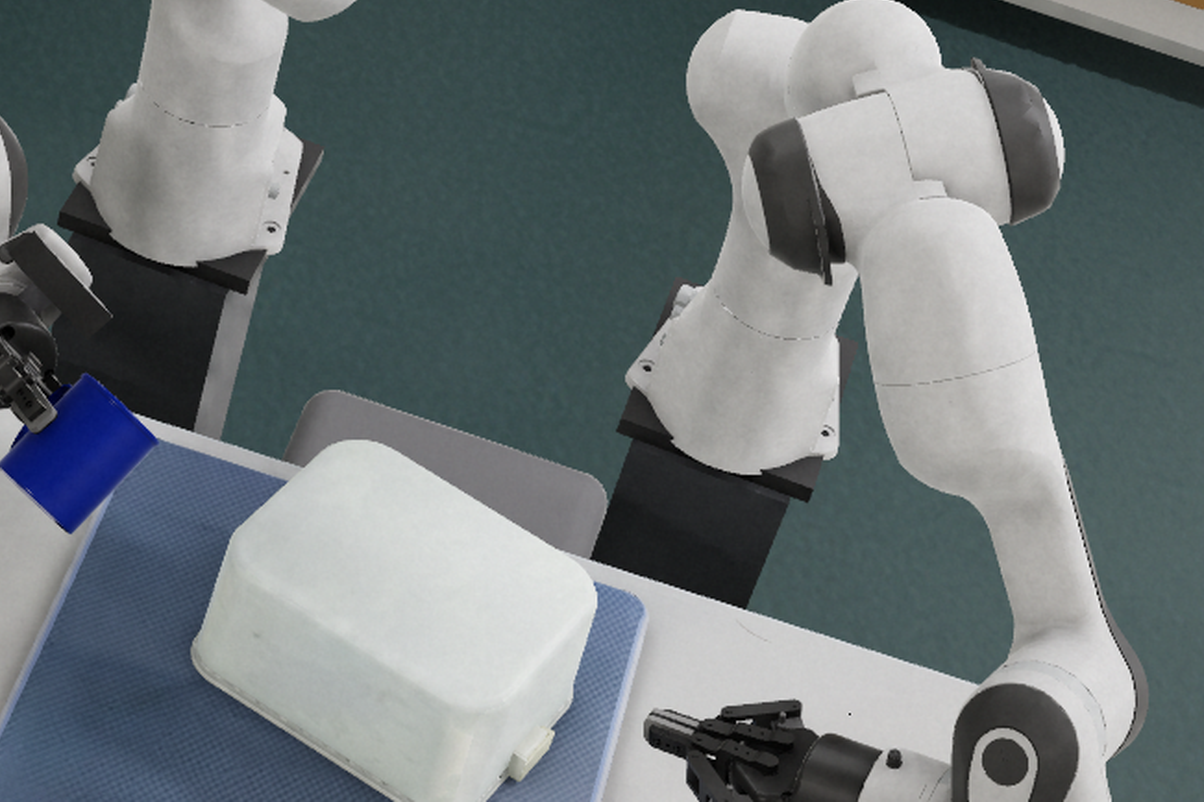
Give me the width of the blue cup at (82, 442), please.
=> 6 centimetres
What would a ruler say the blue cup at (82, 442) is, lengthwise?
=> 9 centimetres
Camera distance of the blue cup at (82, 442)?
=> 230 centimetres
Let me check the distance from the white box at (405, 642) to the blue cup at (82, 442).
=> 27 centimetres
